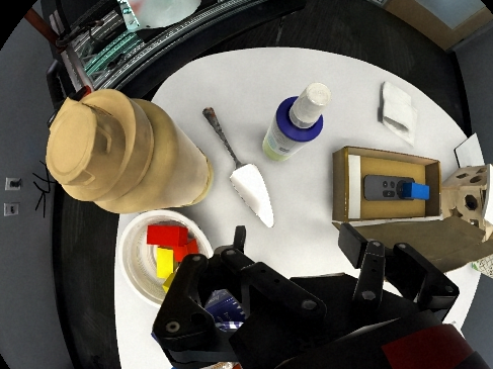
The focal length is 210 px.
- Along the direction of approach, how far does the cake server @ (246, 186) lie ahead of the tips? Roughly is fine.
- 16 cm
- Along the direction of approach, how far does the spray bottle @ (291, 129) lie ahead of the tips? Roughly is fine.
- 5 cm
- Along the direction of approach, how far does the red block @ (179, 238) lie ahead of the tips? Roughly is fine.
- 9 cm
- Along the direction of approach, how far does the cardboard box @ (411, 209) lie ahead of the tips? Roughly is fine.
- 17 cm
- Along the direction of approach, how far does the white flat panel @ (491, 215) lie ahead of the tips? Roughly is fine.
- 3 cm
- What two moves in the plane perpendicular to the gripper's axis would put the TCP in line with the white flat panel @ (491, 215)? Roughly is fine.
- right 43 cm, down 2 cm
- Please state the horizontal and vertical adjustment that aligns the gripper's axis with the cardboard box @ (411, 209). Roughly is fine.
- right 31 cm, down 5 cm
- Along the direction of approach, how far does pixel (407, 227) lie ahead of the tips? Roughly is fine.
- 9 cm
